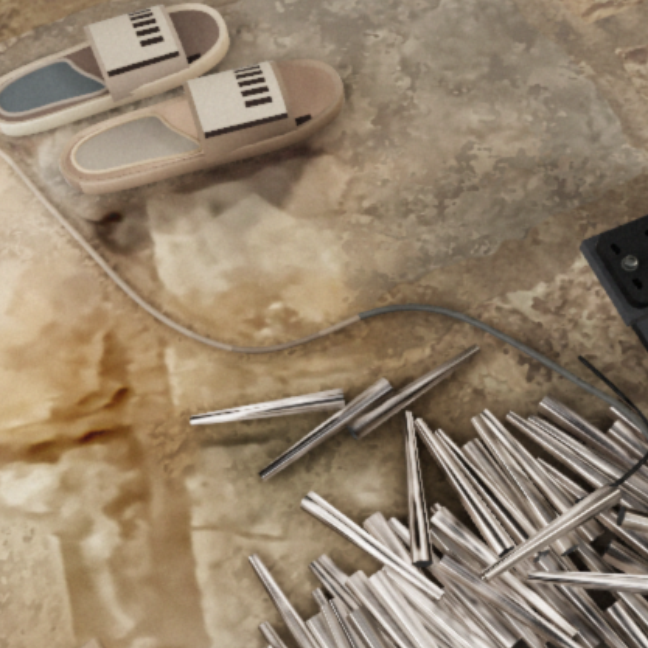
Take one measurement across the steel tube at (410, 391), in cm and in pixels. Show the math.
Actual size ≈ 16.1 cm
Endpoints: (349, 432), (479, 346)
Apparent size = √((479 − 349)² + (432 − 346)²) = 156 px
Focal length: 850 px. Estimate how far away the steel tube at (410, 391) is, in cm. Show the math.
Distance from the camera = focal length × actual size / apparent size = 850 × 16.1 / 156 = 87.7 cm
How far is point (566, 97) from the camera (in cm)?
97.3
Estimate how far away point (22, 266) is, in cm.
96.4
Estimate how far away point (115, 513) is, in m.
0.85
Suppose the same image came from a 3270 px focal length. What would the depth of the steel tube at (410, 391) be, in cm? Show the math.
Distance from the camera = focal length × actual size / apparent size = 3270 × 16.1 / 156 = 337.5 cm
